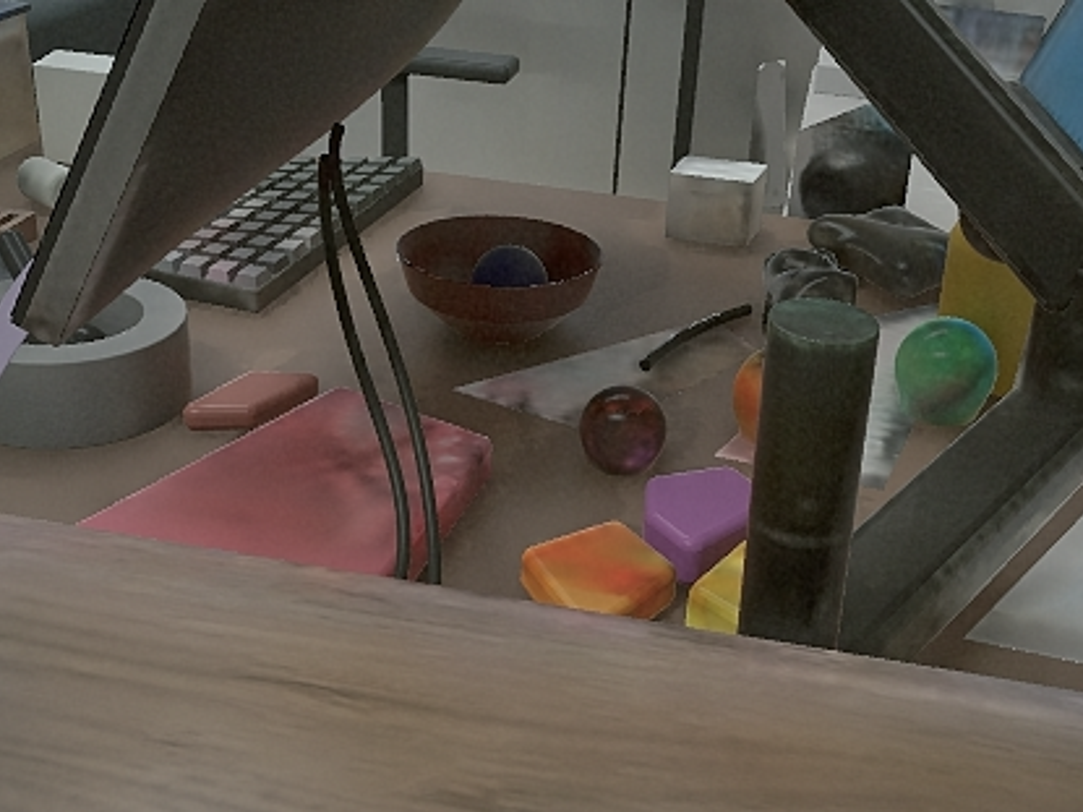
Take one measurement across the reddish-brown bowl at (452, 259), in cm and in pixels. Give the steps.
Real size ≈ 11.3 cm
Opposite edges: (402, 269), (591, 288)
Size in the image = √((591 - 402)² + (288 - 269)²) = 190 px
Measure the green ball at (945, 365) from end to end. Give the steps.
Real size ≈ 6.0 cm
Opposite edges: (945, 318), (945, 425)
Size in the image = 425 - 318 = 107 px
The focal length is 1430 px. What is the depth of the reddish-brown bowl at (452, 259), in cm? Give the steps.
Distance from the camera = focal length · real size / size in the image = 1430 · 11.3 / 190 = 85.0 cm
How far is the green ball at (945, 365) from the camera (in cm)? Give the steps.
Distance from the camera = focal length · real size / size in the image = 1430 · 6.0 / 107 = 80.2 cm
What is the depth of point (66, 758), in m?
0.350
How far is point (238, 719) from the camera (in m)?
0.367
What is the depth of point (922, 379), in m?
0.802
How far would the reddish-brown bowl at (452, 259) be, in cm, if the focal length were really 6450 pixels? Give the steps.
Distance from the camera = focal length · real size / size in the image = 6450 · 11.3 / 190 = 383.6 cm
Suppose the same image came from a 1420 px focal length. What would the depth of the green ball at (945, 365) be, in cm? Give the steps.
Distance from the camera = focal length · real size / size in the image = 1420 · 6.0 / 107 = 79.6 cm
